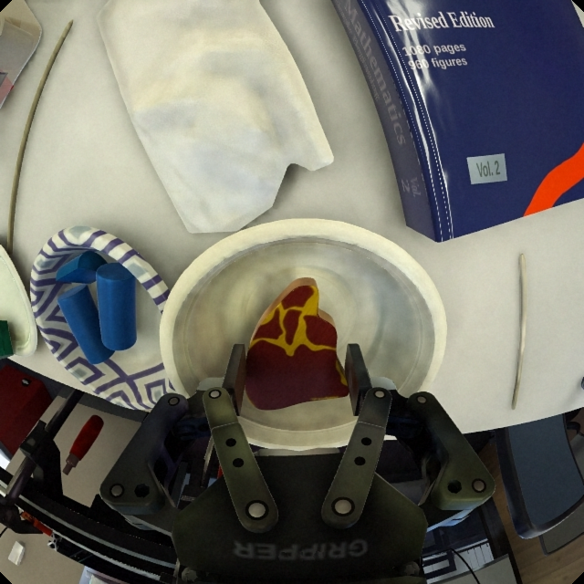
- Nearest to the fingers out of the blue half-round block at (86,270) and the wooden stick at (25,136)?
[A] the blue half-round block
[B] the wooden stick
- A
- lateral/vertical alignment correction for the blue cylinder at (83,309)
[A] 0.16 metres left; 0.02 metres up
[B] 0.16 metres right; 0.02 metres up
- A
- sideways offset the thin stick at (515,401) vs gripper
[A] 0.26 metres left
[B] 0.26 metres right
- B
- How far off is the white crumpled sheet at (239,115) from the hand's fingertips?
[A] 0.07 metres
[B] 0.05 metres
[C] 0.09 metres
[D] 0.14 metres
- D
- How far away from the viewer does the blue cylinder at (83,309) sit?
[A] 0.17 metres
[B] 0.25 metres
- A
